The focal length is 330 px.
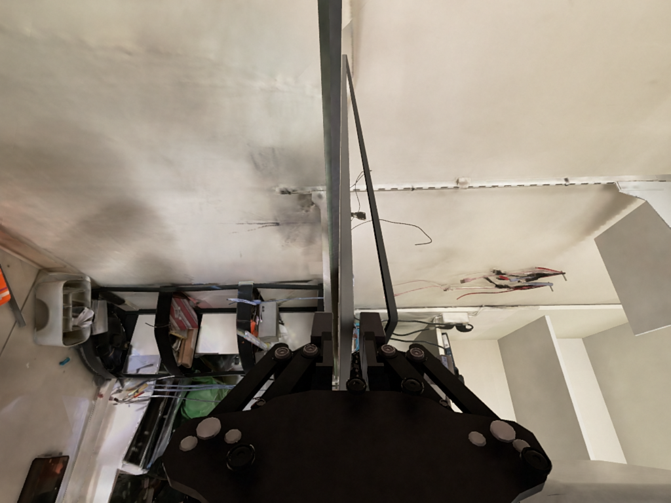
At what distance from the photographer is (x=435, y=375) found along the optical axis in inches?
4.11

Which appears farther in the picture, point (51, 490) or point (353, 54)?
point (51, 490)

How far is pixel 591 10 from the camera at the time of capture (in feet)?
1.275

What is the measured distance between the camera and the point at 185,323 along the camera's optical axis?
44.76 inches

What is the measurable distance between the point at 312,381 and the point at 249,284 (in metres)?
0.999

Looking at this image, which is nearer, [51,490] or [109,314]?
[51,490]

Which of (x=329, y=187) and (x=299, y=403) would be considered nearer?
(x=299, y=403)

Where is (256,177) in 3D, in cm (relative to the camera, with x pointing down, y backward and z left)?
(-14.6, -63.8, 15.5)

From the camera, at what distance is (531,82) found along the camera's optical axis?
1.544 feet

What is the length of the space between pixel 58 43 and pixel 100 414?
122.5 cm

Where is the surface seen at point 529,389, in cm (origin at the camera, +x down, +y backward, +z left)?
(64.6, -152.2, -91.0)

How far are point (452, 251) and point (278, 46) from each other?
70.5 centimetres

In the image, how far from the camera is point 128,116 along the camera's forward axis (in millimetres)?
509

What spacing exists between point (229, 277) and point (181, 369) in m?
0.447

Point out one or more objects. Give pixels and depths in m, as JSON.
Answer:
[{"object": "dark flat rectangular slab", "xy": [44, 481], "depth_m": 0.928}, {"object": "red striped box", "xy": [177, 321], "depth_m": 1.091}, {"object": "light grey caddy", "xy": [48, 331], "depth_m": 0.930}, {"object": "black rack", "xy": [127, 321], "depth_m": 1.295}]

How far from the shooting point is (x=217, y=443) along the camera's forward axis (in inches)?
3.07

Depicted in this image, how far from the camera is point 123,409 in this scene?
3.740ft

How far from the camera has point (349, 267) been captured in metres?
0.160
